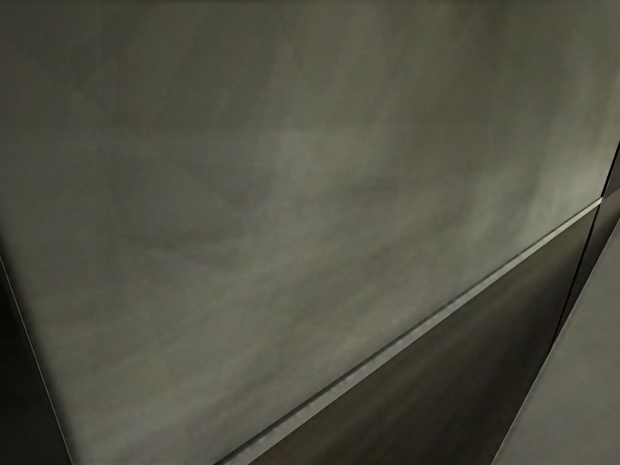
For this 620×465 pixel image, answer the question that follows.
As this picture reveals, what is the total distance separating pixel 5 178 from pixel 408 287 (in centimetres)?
15.8

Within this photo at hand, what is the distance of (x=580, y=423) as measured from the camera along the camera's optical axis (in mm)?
191

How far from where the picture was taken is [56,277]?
0.074 m

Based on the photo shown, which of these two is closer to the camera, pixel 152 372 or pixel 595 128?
pixel 152 372

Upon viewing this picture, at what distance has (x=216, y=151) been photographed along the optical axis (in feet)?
0.290

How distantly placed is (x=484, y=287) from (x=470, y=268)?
3.6cm

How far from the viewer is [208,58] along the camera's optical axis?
8.0cm

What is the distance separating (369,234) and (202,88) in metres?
0.084

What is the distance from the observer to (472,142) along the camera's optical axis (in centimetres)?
17.6

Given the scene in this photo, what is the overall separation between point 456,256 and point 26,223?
19.6 centimetres

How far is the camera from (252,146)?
0.095 metres

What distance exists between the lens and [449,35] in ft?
0.450

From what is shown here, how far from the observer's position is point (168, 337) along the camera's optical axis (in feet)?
0.312

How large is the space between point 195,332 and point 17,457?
0.043 meters

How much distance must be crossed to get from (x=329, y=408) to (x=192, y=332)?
9.0cm

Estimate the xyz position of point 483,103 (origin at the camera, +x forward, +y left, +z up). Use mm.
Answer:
(172, -85, 63)

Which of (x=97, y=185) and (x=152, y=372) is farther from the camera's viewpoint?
(x=152, y=372)

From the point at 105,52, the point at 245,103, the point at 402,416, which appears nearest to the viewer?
the point at 105,52

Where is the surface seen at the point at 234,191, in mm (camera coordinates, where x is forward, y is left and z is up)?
(95, 20, 11)

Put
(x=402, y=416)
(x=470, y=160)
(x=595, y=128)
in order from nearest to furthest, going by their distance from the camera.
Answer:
1. (x=470, y=160)
2. (x=402, y=416)
3. (x=595, y=128)

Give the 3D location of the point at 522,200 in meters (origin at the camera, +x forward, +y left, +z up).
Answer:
(0.254, -0.154, 0.023)

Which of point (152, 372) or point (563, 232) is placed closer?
point (152, 372)

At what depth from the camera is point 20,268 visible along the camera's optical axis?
69mm
